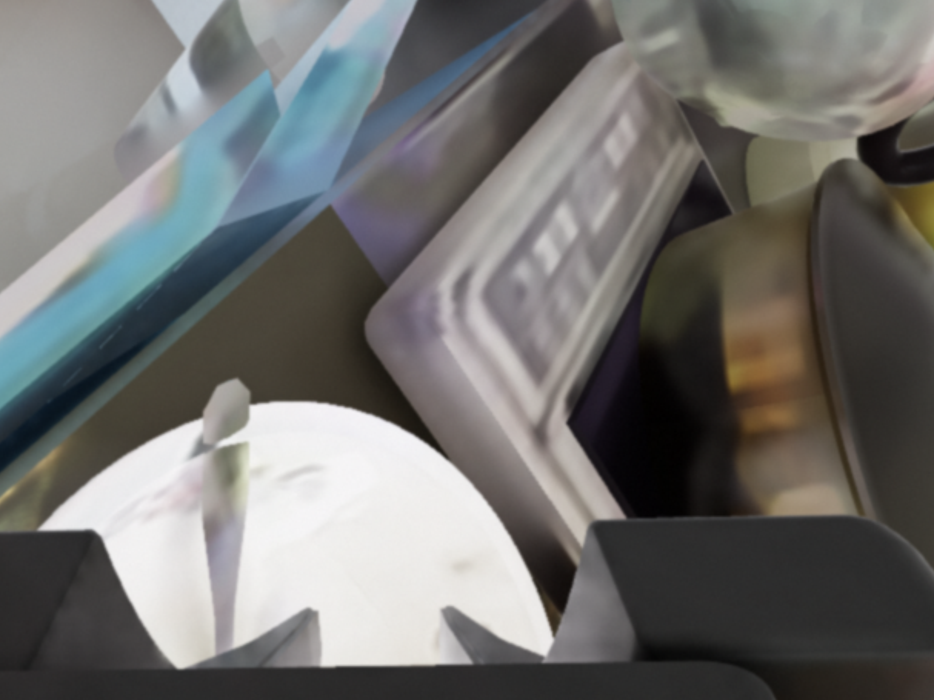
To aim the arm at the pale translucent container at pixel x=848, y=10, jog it 0.199 m to the right and 0.075 m up.
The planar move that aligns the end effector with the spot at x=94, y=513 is 0.060 m to the left and 0.011 m up.
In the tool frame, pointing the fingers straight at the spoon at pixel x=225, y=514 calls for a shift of 0.039 m to the left and 0.014 m down.
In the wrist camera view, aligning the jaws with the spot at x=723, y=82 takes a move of 0.182 m to the right and 0.028 m up.
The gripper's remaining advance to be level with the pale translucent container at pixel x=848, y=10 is 0.257 m.
